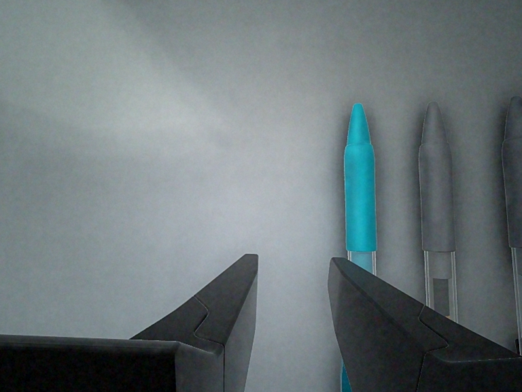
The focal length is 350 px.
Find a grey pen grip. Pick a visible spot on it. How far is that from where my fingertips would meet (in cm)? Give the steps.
Where the fingertips would meet: at (293, 272), depth ≈ 10.7 cm
Grey pen grip: at (442, 187), depth ≈ 13.1 cm
Forward = object depth - fingertip depth = 13.1 - 10.7 = 2.4 cm
Right of the fingertips ≈ 5.8 cm
Down from the fingertips ≈ -2.6 cm
Total distance = sqrt(forward^2 + right^2 + down^2) = sqrt(2.4^2 + 5.8^2 + (-2.6)^2) = 6.8 cm
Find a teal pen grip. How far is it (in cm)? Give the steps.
Location: (357, 126)
Edges: (357, 103), (361, 251)
Apparent size = sqrt((361 - 357)^2 + (251 - 103)^2) = 148 px
Real size ≈ 5.7 cm
Distance = focal length * real size / apparent size = 350 * 5.7 / 148 = 13.5 cm
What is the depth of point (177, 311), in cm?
6.5
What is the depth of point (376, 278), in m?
0.087
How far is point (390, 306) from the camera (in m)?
0.071
